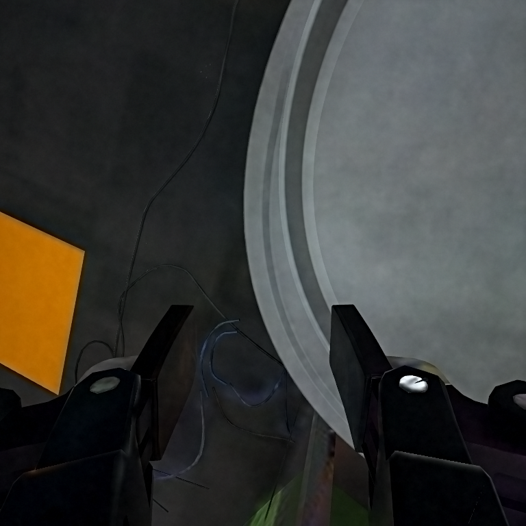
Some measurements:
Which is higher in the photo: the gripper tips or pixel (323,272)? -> Pixel (323,272).
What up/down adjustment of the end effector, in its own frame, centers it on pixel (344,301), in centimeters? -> Down 1.6 centimetres.
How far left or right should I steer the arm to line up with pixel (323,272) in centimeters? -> Right 3.1 centimetres.
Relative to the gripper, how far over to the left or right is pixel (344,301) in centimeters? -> Right 4.2 centimetres.
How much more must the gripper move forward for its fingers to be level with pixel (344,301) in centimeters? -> 6.0 centimetres.
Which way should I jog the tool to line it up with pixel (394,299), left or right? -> Right.
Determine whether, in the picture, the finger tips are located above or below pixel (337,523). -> Above.
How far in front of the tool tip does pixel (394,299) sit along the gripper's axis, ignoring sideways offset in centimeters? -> 5.5 centimetres.
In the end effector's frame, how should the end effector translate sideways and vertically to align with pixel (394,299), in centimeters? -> Right 6.5 centimetres and down 1.3 centimetres.
